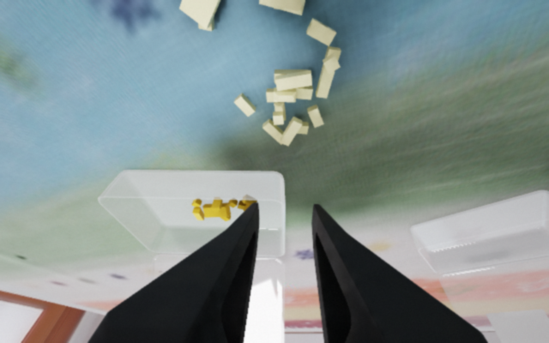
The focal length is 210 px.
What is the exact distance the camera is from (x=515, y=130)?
90 mm

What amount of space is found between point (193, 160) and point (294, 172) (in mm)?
54

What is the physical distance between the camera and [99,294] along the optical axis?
32.7 cm

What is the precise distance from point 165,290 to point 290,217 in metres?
0.10

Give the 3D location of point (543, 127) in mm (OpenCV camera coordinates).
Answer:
(113, -18, 88)

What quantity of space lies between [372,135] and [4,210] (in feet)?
0.85

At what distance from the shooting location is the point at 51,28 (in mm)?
70

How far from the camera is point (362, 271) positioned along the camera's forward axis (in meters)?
0.06

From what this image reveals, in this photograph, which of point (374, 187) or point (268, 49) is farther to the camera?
point (374, 187)

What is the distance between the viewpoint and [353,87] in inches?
3.13

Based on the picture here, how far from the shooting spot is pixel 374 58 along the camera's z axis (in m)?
0.07

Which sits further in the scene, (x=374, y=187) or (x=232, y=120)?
(x=374, y=187)

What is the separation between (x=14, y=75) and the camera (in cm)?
8.2

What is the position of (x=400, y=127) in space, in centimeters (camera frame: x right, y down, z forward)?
(5.4, -1.9, 9.1)

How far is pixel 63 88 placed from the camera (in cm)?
8.5

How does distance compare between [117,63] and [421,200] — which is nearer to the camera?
[117,63]

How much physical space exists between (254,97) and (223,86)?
1.3cm
